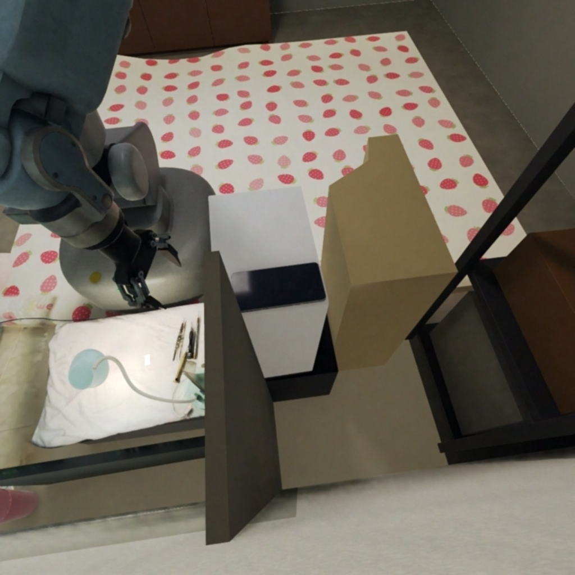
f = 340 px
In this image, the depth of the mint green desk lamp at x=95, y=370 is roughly 29.2 inches.
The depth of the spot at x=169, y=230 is 44.9 inches.
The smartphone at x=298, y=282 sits 22.6 inches from the camera.
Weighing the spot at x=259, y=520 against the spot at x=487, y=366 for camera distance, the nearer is the spot at x=259, y=520.
